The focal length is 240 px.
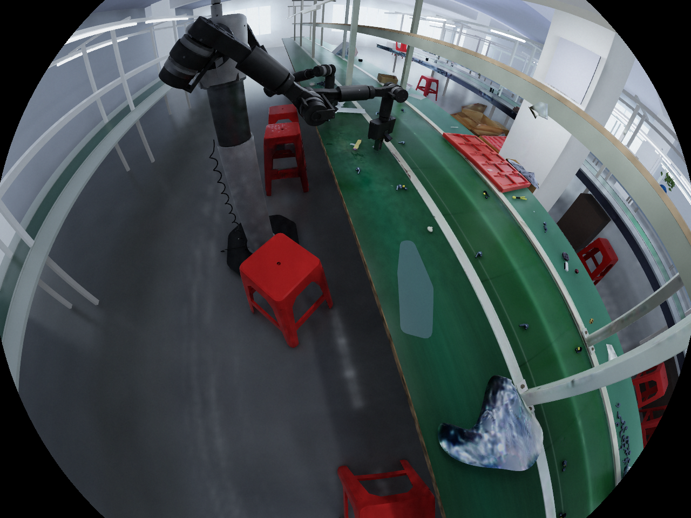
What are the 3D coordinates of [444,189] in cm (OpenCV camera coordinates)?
(41.4, -29.2, 93.3)

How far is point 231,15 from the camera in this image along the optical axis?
1.448 feet

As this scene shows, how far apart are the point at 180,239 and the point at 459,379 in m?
1.992

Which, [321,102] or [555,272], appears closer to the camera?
[321,102]

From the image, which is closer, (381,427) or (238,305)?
(381,427)

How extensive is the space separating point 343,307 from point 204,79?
135.1 cm

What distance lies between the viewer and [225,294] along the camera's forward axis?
1410 mm

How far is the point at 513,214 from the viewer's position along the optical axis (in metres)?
0.893

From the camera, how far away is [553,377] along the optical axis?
0.497 meters

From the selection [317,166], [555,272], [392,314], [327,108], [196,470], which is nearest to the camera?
[392,314]

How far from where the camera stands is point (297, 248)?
1.075m

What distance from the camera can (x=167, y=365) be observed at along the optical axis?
109.4 centimetres

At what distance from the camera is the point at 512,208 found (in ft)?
2.998

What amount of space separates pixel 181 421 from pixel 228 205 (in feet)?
5.399

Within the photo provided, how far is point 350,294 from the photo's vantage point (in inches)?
58.58

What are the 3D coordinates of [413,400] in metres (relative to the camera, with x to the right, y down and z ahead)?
(0.155, 0.323, 0.476)

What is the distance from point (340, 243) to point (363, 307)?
0.497 m
